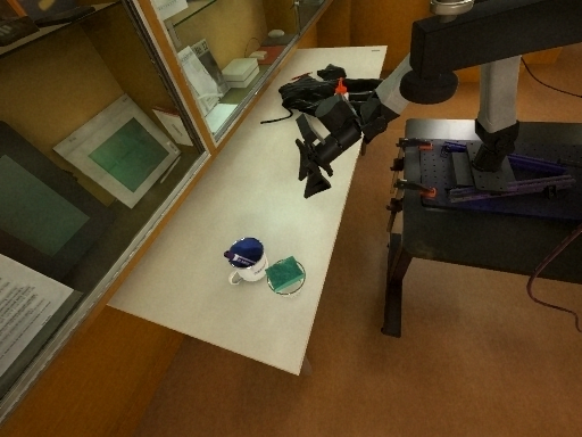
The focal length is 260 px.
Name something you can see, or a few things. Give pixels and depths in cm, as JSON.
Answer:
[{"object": "green sponge", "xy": [289, 269], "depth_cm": 62.6}]

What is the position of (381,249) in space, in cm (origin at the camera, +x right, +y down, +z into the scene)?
(55.4, 19.2, 158.9)

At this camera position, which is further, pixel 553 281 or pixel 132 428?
pixel 553 281

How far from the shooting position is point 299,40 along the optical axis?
5.193 feet

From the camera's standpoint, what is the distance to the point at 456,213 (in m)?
0.687

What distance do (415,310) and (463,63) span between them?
4.751 ft

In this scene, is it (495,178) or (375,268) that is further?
(375,268)

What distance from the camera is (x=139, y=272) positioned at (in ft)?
2.632

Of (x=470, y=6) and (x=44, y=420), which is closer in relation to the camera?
(x=470, y=6)

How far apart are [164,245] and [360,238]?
118.3 cm

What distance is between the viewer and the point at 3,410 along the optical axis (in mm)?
506

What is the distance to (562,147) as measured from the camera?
0.768m

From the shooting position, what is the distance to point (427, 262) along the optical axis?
1495 millimetres

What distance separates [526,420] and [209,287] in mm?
1348

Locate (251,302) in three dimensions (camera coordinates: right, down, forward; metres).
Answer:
(-0.105, 0.223, 0.690)

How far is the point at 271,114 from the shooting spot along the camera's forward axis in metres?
1.286

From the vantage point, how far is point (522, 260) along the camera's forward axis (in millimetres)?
585

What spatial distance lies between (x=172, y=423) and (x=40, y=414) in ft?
1.799
